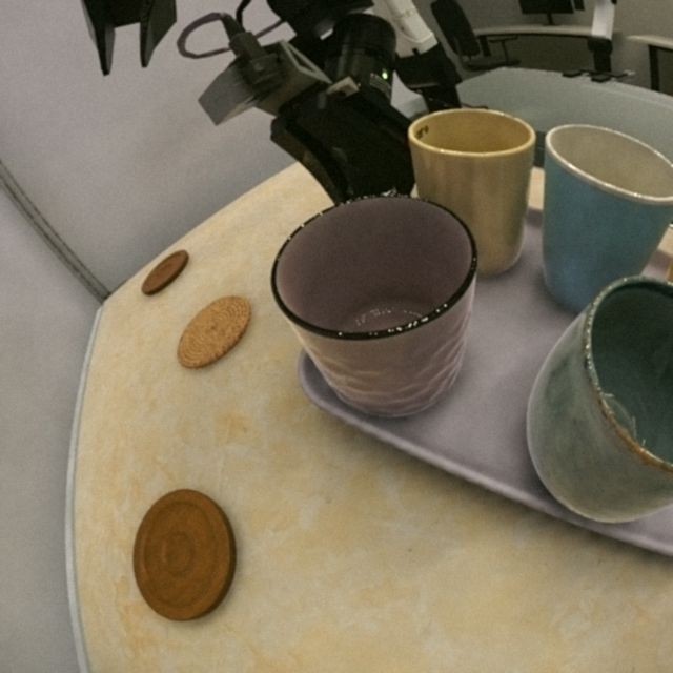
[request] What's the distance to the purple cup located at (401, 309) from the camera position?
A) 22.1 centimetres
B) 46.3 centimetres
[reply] A)
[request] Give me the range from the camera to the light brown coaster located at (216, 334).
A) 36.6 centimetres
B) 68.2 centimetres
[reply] A)
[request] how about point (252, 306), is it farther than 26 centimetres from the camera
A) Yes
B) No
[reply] A)
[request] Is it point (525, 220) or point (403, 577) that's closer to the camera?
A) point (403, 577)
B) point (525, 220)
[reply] A)
